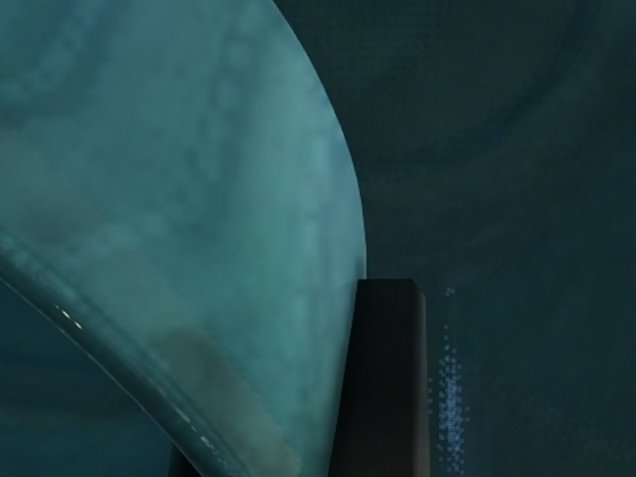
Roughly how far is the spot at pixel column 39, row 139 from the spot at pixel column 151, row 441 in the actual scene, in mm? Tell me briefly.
Roughly 74 millimeters.
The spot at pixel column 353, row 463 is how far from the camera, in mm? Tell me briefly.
Somewhere near 114 millimeters.
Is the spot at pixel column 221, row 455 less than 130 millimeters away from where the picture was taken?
Yes
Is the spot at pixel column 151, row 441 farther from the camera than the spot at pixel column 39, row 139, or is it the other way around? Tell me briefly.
The spot at pixel column 151, row 441 is further away.
